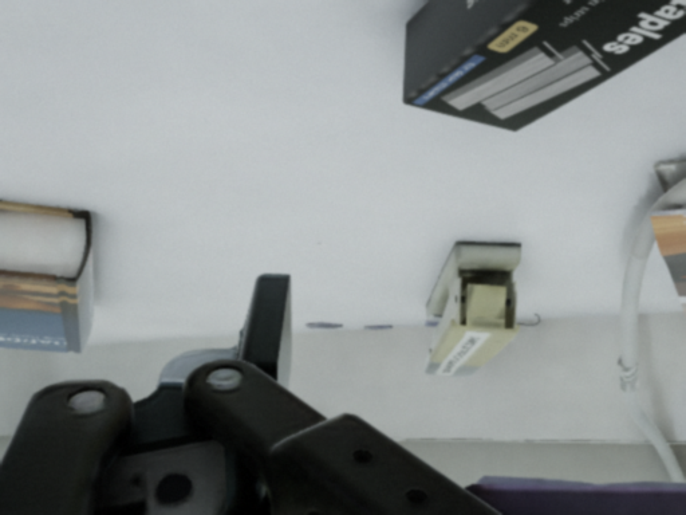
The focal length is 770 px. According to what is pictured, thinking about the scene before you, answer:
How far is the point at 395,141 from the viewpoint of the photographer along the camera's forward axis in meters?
0.321

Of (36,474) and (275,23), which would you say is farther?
(275,23)

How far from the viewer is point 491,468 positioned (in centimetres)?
66.6

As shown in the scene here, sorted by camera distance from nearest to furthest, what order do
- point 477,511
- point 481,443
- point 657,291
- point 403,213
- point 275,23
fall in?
point 477,511
point 275,23
point 403,213
point 657,291
point 481,443

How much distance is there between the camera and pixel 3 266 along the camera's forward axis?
40.1 centimetres

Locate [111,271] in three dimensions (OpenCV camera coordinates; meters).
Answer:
(-0.164, 0.010, 0.548)

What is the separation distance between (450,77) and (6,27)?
0.473 feet

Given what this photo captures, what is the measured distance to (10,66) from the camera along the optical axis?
27.1 cm

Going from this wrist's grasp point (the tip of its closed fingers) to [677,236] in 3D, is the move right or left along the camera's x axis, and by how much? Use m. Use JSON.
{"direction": "right", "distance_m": 0.119}

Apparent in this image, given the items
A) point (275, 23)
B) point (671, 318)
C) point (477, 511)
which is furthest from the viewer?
point (671, 318)

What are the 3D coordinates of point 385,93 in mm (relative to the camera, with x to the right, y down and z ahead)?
(15, -60, 281)

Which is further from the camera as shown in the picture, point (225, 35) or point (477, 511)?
point (225, 35)

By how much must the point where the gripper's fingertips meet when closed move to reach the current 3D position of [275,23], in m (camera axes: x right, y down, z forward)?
(-0.053, -0.081, 0.069)

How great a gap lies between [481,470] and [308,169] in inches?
16.17

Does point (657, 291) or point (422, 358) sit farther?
point (422, 358)

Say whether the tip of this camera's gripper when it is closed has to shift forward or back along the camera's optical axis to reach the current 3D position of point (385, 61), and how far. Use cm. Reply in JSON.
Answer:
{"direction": "forward", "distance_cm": 8.8}

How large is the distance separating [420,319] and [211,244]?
0.259 meters

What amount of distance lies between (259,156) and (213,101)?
52mm

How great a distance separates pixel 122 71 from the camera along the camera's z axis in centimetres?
27.2

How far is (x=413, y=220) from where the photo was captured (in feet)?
1.372

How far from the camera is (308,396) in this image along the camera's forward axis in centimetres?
73.8

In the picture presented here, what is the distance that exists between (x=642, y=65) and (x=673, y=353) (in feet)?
1.341

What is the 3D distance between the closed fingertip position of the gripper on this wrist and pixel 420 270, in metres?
0.347

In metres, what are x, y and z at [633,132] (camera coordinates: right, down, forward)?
(0.114, -0.049, 0.305)

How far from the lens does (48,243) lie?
0.412m

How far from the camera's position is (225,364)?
115 millimetres

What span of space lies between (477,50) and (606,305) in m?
0.447
